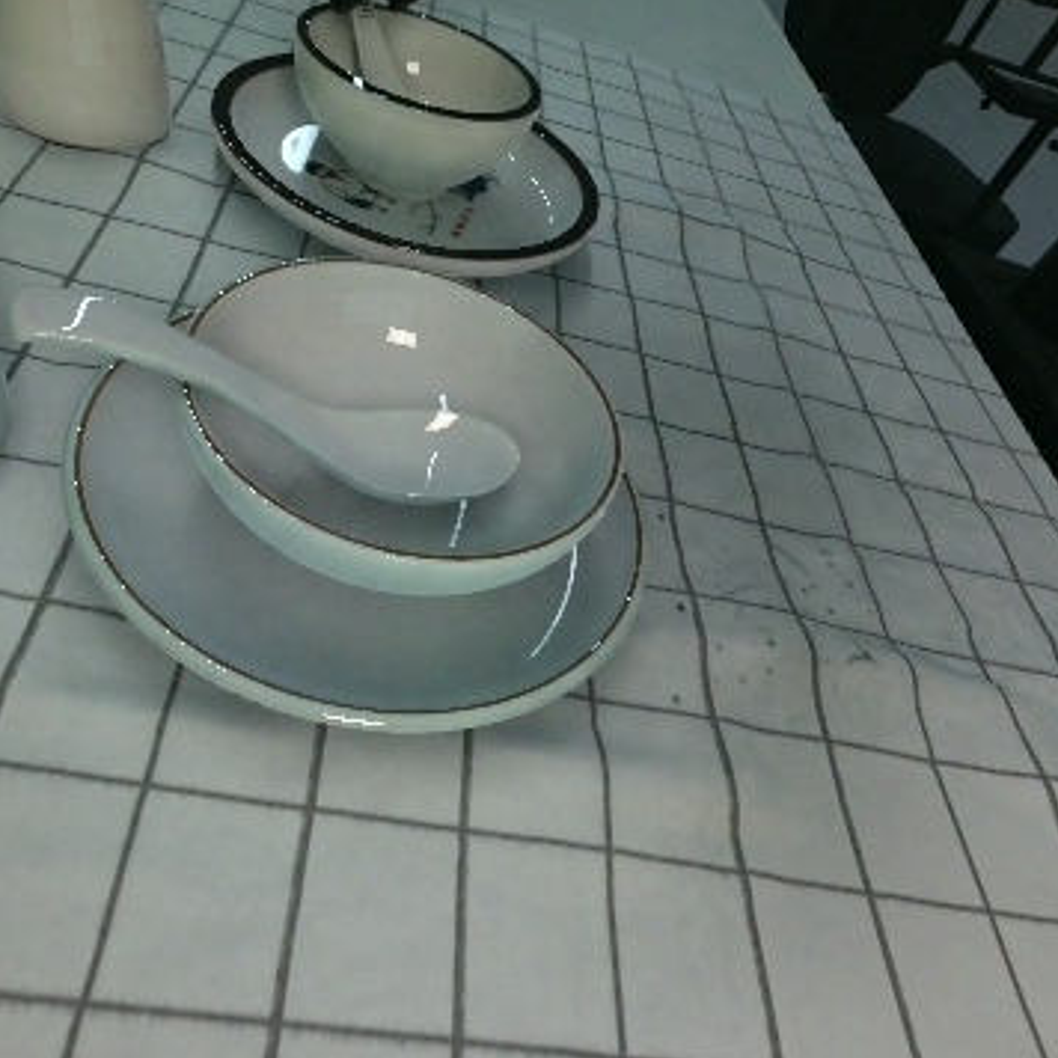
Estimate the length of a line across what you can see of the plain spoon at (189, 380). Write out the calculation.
Actual size ≈ 13.8 cm
Edges: (9, 322), (504, 481)
Size in pixels = sqrt((504 - 9)^2 + (481 - 322)^2) = 520 px
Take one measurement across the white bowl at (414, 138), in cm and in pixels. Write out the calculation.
Actual size ≈ 10.0 cm
Edges: (294, 67), (519, 142)
Size in pixels = sqrt((519 - 294)^2 + (142 - 67)^2) = 237 px
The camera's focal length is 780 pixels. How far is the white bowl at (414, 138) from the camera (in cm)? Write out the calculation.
Depth = focal length * actual size / size in pixels = 780 * 10.0 / 237 = 32.9 cm
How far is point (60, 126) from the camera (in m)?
0.335
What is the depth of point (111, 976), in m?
0.163
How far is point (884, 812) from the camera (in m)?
0.236
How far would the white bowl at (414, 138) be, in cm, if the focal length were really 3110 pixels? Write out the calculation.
Depth = focal length * actual size / size in pixels = 3110 * 10.0 / 237 = 131.2 cm
